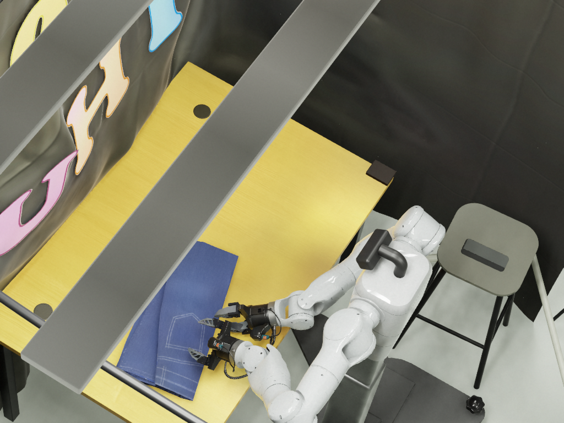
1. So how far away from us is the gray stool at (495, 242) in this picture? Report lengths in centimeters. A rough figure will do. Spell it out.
four hundred ninety centimetres
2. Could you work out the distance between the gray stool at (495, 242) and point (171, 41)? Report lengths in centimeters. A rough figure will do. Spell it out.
one hundred twenty-six centimetres
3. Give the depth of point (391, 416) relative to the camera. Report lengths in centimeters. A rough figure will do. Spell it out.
five hundred eighteen centimetres
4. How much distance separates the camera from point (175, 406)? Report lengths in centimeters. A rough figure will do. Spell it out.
two hundred ninety-eight centimetres
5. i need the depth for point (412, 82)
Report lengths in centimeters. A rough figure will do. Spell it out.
five hundred five centimetres
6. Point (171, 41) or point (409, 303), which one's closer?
point (409, 303)
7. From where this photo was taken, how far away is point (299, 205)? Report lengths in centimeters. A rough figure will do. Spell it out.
four hundred seventy-eight centimetres
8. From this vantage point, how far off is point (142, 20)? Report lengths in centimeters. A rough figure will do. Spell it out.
four hundred forty-five centimetres
